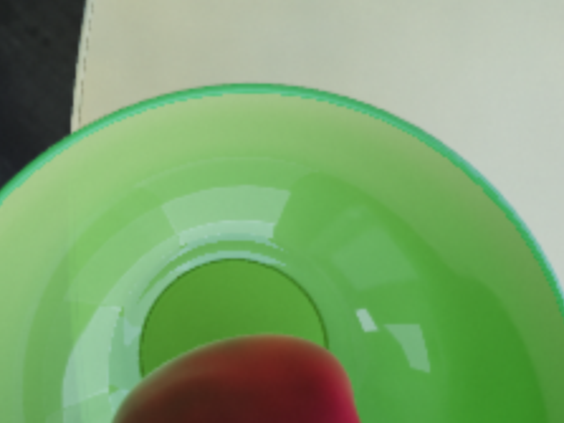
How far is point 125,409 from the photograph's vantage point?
0.568ft

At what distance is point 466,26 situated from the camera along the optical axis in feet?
0.746

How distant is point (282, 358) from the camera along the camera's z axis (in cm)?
17.5

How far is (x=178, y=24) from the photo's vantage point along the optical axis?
217mm

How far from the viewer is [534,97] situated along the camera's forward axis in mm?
231

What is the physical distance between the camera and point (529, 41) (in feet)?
0.754
